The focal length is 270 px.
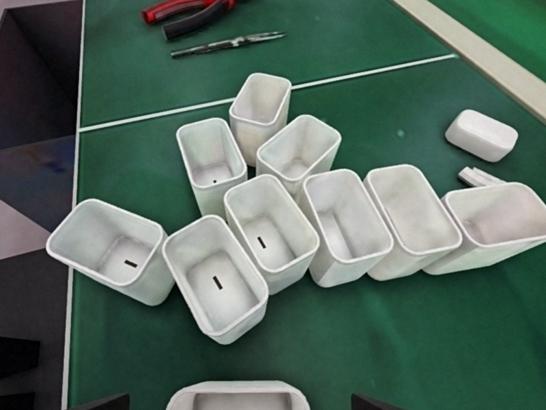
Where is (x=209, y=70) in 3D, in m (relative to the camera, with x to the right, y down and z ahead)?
(-0.060, -0.125, 0.241)

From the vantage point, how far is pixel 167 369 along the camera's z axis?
128mm

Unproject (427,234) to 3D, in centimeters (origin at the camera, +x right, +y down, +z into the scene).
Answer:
(7.7, 1.4, 14.3)

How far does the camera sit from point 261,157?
0.149m

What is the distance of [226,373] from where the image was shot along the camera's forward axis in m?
0.129

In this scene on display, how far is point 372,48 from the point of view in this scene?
0.272 meters

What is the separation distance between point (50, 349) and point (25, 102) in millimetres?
767

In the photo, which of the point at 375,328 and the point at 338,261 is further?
the point at 375,328

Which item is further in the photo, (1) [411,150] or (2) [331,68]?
(2) [331,68]

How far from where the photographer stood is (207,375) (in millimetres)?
128

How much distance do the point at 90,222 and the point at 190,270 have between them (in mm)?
56

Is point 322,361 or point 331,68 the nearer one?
point 322,361

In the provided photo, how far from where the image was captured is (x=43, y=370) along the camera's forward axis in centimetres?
56.3

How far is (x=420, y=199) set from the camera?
5.59 inches

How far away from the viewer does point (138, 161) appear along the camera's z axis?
186 mm

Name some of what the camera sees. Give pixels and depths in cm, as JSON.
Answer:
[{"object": "red handled pliers", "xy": [225, 1], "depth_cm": 28.4}]

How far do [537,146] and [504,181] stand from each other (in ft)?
0.197

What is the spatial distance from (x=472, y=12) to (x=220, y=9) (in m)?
0.290
